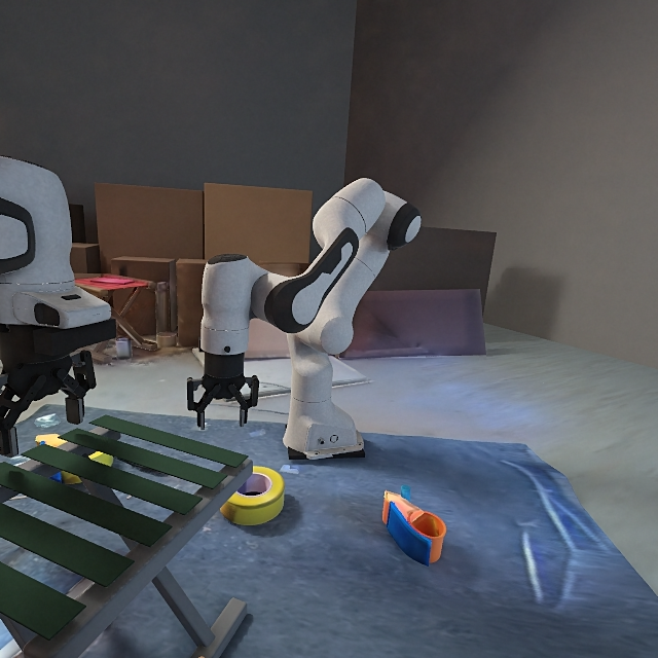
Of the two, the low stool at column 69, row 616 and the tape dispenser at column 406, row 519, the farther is the tape dispenser.
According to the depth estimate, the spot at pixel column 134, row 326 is 206.2 centimetres from the camera.
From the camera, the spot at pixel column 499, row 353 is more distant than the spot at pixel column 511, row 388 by 52.1 centimetres.
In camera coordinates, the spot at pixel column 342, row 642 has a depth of 57.7 centimetres.
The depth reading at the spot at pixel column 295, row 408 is 104.0 centimetres.
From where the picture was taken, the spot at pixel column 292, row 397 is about 104.7 centimetres away.
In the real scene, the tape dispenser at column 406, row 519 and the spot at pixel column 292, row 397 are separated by 42.3 centimetres, point to point.
